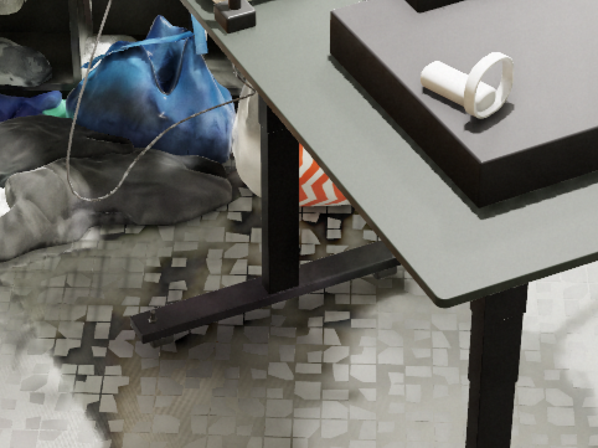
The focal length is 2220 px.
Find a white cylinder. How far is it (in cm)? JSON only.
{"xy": [448, 87], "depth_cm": 305.8}
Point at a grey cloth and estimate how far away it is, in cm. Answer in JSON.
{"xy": [14, 62], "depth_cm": 478.5}
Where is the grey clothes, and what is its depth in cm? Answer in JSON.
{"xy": [209, 186], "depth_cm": 454.9}
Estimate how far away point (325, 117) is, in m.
3.192
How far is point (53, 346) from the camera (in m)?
4.225
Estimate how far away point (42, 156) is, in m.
4.583
